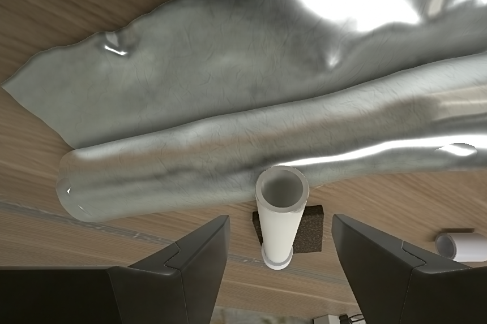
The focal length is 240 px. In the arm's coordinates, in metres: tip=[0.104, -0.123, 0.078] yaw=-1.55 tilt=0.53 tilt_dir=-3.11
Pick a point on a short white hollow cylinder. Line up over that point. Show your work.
Short white hollow cylinder: at (473, 245)
Spot straight below the gripper: (280, 217)
Error right in the image: about 0.231 m
Error up in the image: about -0.159 m
Image right, in the arm's axes = (cos(yaw), sin(yaw)) = (cos(-1.55), sin(-1.55)) = (0.021, -1.000)
Image up, in the arm's axes = (-sin(yaw), cos(yaw)) = (1.000, 0.021)
Move = error right * image right + error up * image up = 0.231 * (0.021, -1.000) + (-0.159) * (1.000, 0.021) = (-0.154, -0.234) m
Goal = tip + move = (0.104, -0.123) + (-0.154, -0.234) = (-0.050, -0.357) m
Distance to move = sqrt((-0.154)^2 + (-0.234)^2) = 0.280 m
Lined up before the move (within 0.02 m)? 0.280 >= 0.02, so no
